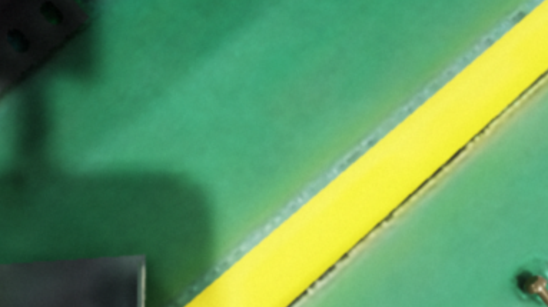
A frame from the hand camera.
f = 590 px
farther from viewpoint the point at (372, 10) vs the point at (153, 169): The point at (372, 10)
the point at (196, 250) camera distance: 7.8 in
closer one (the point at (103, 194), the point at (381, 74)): The point at (103, 194)
